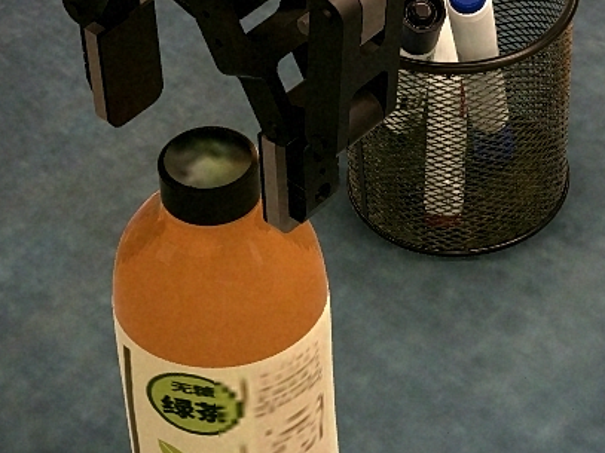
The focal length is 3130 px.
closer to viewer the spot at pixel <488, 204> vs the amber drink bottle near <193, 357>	The amber drink bottle near <193, 357>
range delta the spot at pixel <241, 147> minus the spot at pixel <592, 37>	-31.0 centimetres
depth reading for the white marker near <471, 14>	104.4 centimetres
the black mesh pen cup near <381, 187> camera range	113.8 centimetres
